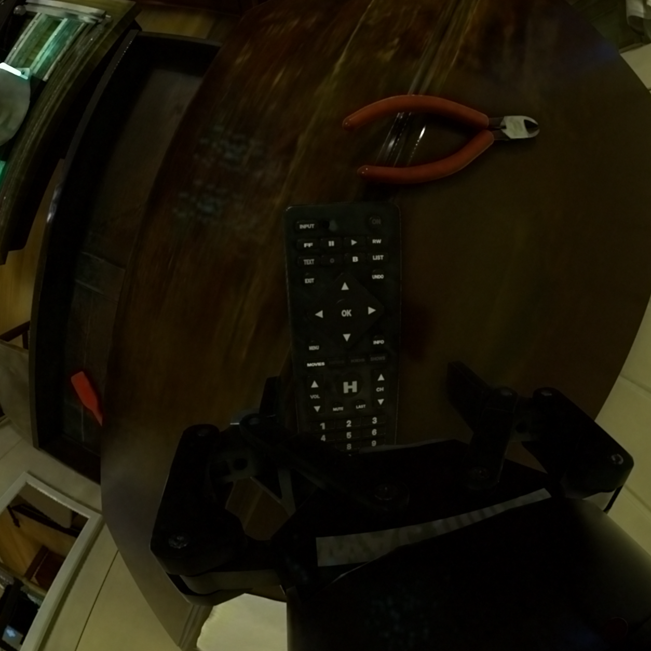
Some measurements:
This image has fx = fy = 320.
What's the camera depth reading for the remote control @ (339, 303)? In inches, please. 5.8
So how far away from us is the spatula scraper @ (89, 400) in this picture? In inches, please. 21.8
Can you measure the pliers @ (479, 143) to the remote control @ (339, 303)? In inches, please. 4.6
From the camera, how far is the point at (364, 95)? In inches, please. 6.3
